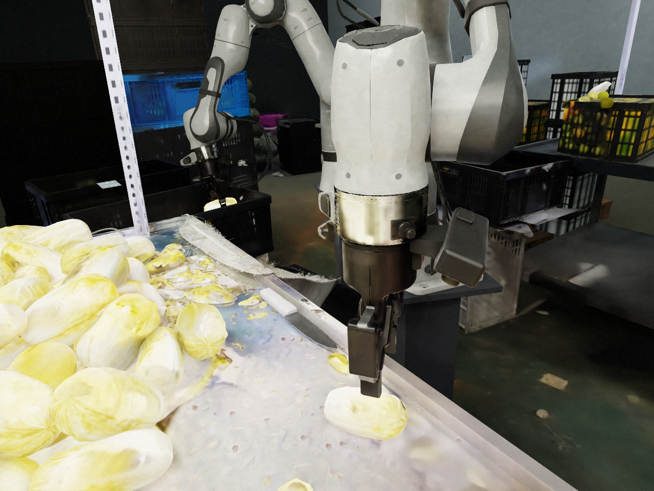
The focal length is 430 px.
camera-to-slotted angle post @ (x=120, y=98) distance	109.8 cm
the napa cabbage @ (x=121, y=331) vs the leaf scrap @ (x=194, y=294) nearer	the napa cabbage
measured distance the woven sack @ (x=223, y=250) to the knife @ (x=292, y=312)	33.4 cm
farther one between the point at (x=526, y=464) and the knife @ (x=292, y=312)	the knife @ (x=292, y=312)
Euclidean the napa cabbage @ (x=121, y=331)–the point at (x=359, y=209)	41.6 cm
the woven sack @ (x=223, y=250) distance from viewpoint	101.7 cm
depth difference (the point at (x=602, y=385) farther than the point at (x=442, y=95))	132.0 cm
